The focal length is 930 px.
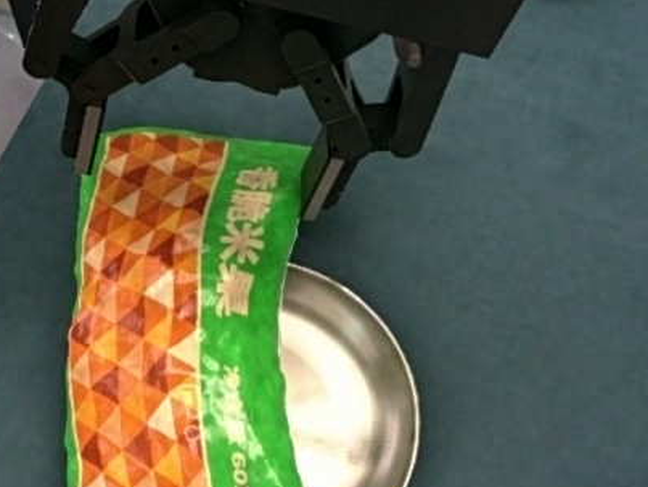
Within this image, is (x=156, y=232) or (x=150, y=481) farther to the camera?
(x=156, y=232)

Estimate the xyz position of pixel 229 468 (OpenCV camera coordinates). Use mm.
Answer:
(-33, 77, 314)

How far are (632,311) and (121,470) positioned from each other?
22.7cm

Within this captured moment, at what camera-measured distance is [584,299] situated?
0.412m

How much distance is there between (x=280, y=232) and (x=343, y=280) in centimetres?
5.4

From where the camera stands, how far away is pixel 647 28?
19.25 inches

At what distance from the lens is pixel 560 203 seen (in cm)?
43.5

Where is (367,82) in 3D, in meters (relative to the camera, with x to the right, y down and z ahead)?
(0.020, -0.078, 0.462)

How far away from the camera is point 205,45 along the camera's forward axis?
0.304 m

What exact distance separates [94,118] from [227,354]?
3.90 inches

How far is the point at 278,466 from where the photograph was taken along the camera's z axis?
0.320 meters

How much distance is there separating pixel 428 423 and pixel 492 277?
0.243 ft

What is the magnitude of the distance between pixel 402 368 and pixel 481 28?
0.172m

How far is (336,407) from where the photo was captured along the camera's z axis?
378 mm

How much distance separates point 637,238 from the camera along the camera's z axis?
1.406ft

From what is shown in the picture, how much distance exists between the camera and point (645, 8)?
495 millimetres

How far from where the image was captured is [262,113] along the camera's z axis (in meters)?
0.450

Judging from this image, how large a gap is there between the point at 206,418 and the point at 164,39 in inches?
5.09

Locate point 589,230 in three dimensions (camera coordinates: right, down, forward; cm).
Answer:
(11.6, -0.5, 42.9)
